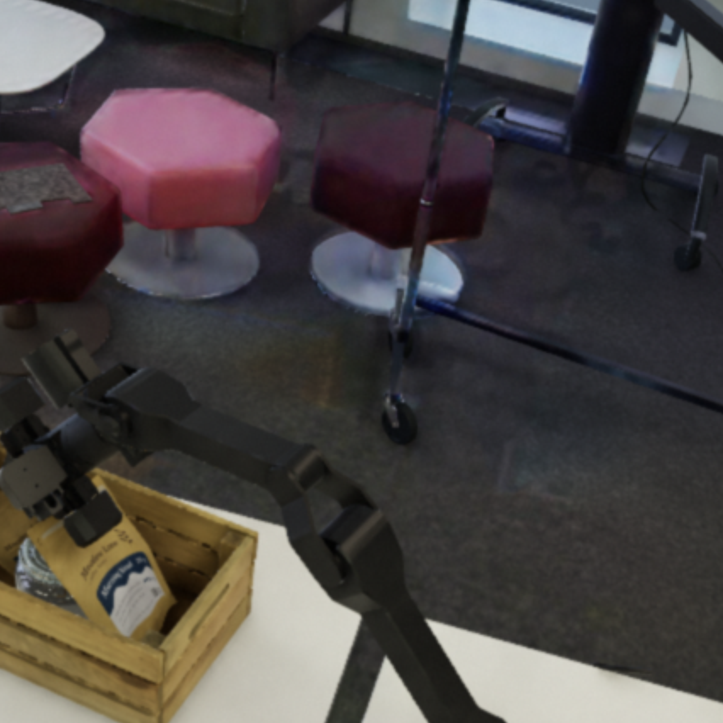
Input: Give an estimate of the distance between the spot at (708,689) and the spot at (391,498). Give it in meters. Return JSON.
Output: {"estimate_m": 0.82}
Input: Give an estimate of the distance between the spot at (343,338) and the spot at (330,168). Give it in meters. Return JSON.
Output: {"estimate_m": 0.43}
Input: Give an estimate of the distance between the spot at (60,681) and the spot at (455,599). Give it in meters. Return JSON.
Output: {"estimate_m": 1.35}
